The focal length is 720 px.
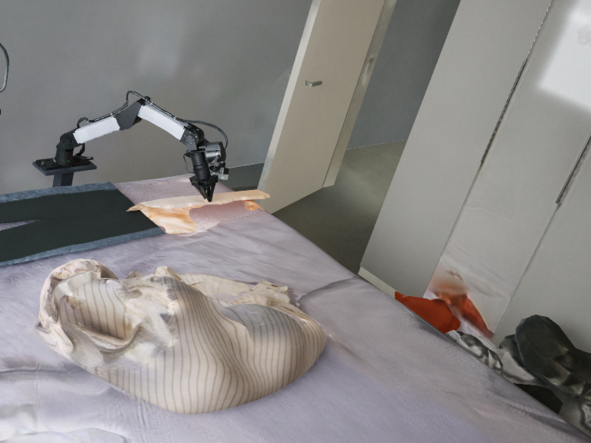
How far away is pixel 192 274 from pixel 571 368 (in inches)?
55.23

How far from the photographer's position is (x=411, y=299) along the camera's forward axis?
3396mm

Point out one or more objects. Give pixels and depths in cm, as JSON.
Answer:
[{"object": "pale orange cloth", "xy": [175, 221], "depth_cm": 268.5}, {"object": "black pants", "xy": [63, 231], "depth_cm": 239.0}]

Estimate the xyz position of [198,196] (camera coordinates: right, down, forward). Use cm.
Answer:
(-37.3, -9.6, 277.0)

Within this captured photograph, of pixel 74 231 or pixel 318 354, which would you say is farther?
pixel 74 231

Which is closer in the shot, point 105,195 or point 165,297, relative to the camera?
point 165,297

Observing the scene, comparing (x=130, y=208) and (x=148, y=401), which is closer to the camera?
(x=148, y=401)

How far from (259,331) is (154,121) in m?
1.003

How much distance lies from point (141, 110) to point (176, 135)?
15.5 centimetres

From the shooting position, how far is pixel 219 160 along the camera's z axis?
2.629 m

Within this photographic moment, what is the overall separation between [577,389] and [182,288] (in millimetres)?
1515

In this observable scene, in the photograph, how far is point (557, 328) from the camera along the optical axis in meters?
2.890

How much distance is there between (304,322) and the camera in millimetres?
2193

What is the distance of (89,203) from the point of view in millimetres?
2600

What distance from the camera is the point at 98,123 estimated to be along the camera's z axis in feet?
8.777

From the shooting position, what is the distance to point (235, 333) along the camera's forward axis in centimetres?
200.8

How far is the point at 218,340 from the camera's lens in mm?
1925

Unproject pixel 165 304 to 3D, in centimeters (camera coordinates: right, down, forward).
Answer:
(-34.5, 21.9, 191.1)
